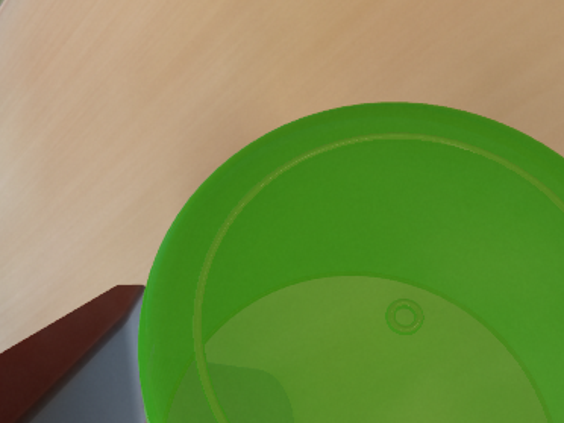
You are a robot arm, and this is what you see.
The depth of the spot at pixel (102, 273) is 56.6 cm.
Of the spot at pixel (502, 75) and the green plastic cup at (385, 372), the more distant from the viewpoint is the spot at pixel (502, 75).
Between the spot at pixel (117, 34) and the spot at pixel (326, 2), the one that lies farther from the camera is the spot at pixel (117, 34).
The distance separating the spot at pixel (502, 75) and the green plastic cup at (385, 372) is roughly 27.0 cm.
Of the spot at pixel (68, 153) and the spot at pixel (173, 62), the more remote from the camera is the spot at pixel (68, 153).
In this image, the depth of the spot at pixel (93, 217) is roughly 58.3 cm.
